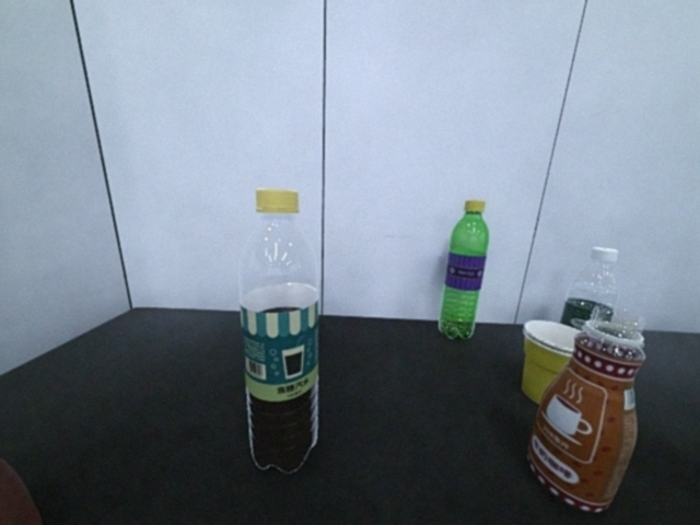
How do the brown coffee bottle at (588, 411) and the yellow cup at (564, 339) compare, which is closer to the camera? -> Closer: the brown coffee bottle
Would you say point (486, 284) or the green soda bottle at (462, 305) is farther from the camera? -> That's point (486, 284).
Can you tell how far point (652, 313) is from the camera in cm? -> That's 50.9 cm.
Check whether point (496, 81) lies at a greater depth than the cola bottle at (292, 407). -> Yep.
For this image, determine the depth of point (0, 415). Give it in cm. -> That's 26.5 cm.
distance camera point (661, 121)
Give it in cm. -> 42.4 cm, roughly.
